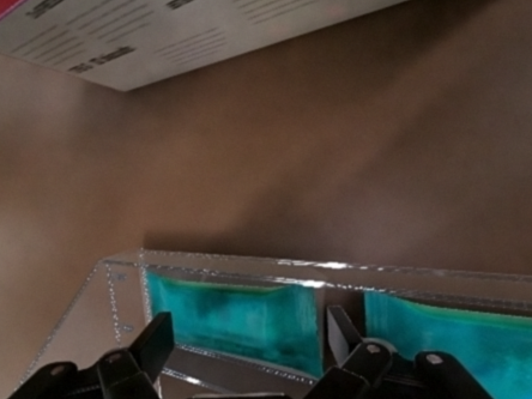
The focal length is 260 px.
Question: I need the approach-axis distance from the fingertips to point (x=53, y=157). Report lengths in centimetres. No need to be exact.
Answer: 10 centimetres

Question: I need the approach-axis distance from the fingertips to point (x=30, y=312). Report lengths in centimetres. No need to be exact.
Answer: 15 centimetres

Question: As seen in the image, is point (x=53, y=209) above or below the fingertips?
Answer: above

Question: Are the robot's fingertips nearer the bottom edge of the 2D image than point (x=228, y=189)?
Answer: yes

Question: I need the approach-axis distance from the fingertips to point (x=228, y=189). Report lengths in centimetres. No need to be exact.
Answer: 2 centimetres

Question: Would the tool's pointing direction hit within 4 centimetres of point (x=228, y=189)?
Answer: no

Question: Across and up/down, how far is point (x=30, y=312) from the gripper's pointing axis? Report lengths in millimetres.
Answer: 280 millimetres left, then 75 millimetres down

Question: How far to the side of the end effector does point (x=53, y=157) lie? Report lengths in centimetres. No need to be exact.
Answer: 20 centimetres left

